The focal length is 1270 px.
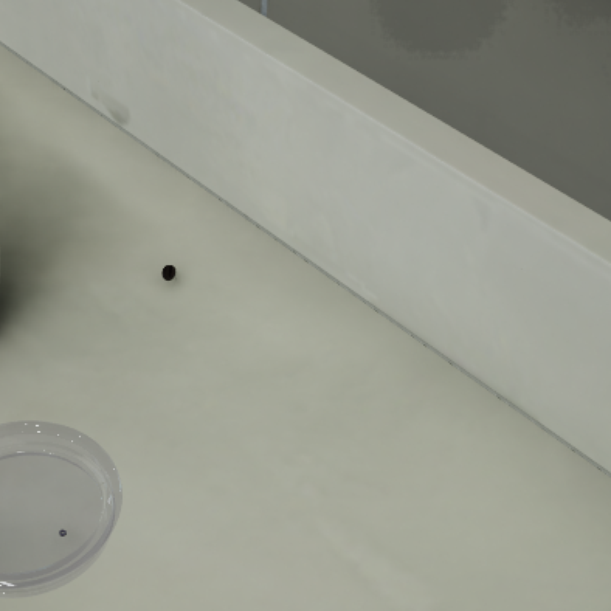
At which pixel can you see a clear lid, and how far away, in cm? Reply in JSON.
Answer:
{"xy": [61, 493], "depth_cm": 51.4}

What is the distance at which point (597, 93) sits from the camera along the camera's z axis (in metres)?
0.474

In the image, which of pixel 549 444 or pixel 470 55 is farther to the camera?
pixel 549 444

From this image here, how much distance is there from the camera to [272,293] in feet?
2.006

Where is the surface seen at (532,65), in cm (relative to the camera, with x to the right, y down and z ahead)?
(8.7, -9.2, 49.0)

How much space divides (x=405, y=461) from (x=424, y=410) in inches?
1.22

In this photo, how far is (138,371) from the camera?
572mm

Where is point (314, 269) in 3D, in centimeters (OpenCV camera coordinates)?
(0.4, -1.8, 62.5)

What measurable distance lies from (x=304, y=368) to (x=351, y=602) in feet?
0.408

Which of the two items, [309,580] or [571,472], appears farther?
[571,472]

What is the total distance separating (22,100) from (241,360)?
0.234 m

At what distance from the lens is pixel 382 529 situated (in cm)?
51.6

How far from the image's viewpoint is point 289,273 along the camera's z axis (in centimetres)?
62.2

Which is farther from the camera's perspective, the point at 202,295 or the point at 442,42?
the point at 202,295

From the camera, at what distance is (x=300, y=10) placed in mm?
574

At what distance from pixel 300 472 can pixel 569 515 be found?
0.114 metres

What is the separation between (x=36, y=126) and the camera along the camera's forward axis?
2.289 ft

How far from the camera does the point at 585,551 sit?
51.2cm
